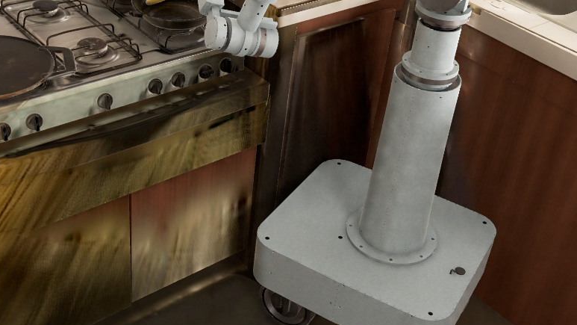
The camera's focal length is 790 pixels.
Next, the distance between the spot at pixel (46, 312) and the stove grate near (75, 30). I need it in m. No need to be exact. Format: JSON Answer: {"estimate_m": 0.7}
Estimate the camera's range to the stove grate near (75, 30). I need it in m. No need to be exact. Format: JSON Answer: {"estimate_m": 1.9}
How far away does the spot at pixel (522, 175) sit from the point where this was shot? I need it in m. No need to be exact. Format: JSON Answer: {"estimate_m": 2.2}
